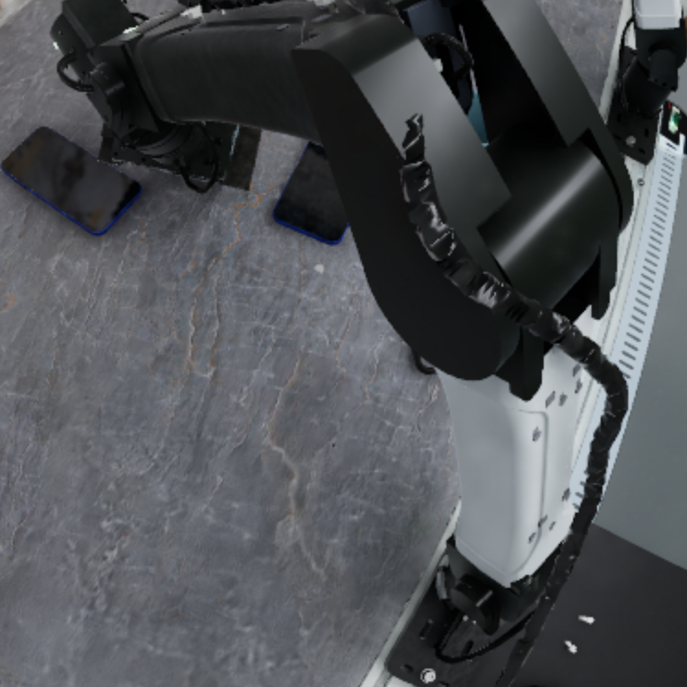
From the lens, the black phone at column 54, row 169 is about 58 cm away.
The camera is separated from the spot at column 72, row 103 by 62 cm.
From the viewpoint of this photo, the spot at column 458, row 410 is 29 cm away.
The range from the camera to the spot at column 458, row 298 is 20 cm.
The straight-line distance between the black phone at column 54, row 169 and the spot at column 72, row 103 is 10 cm.
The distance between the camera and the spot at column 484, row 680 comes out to 48 cm.
